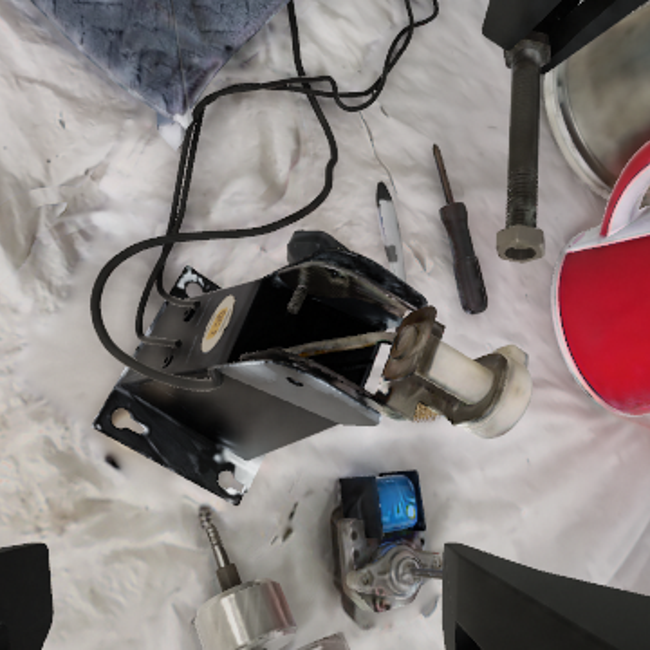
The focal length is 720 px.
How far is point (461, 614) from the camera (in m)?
0.098
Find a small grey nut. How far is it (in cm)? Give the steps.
Pixel: (535, 237)
Endpoints: (496, 243), (545, 243)
Size in pixels = 545 − 496 = 49 px
Physical size ≈ 1.2 cm
Depth = focal length × physical size ÷ size in pixels = 720 × 1.2 ÷ 49 = 17.6 cm
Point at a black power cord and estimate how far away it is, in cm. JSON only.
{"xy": [157, 374], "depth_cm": 33.0}
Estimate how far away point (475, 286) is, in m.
0.525
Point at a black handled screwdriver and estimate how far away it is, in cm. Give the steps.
Pixel: (461, 250)
Endpoints: (436, 144), (477, 313)
Size in pixels = √((477 − 436)² + (313 − 144)²) = 174 px
Physical size ≈ 13.3 cm
Depth = focal length × physical size ÷ size in pixels = 720 × 13.3 ÷ 174 = 55.0 cm
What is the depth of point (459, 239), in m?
0.531
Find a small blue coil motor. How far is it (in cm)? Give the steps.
Pixel: (385, 558)
Endpoints: (379, 473), (397, 608)
Size in pixels = √((397 − 379)² + (608 − 473)²) = 136 px
Physical size ≈ 8.0 cm
Depth = focal length × physical size ÷ size in pixels = 720 × 8.0 ÷ 136 = 42.4 cm
